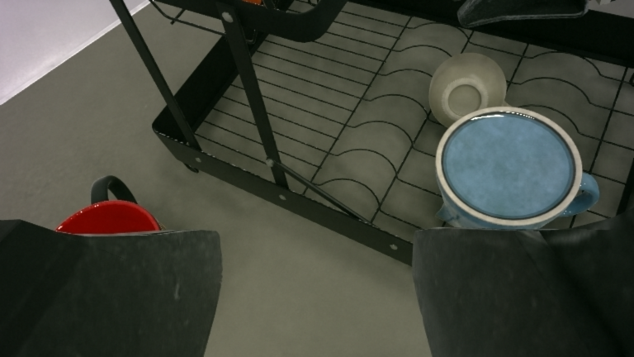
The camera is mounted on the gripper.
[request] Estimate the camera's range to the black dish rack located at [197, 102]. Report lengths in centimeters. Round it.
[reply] 49 centimeters
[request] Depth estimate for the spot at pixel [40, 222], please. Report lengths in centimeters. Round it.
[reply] 51 centimeters
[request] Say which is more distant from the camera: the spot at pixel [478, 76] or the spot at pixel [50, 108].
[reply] the spot at pixel [50, 108]
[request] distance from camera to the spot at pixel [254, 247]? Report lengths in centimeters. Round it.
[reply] 45 centimeters
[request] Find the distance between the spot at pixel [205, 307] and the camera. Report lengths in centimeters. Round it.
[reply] 10 centimeters
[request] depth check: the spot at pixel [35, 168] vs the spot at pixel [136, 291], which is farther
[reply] the spot at pixel [35, 168]
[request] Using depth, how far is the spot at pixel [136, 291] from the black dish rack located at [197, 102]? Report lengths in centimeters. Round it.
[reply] 45 centimeters
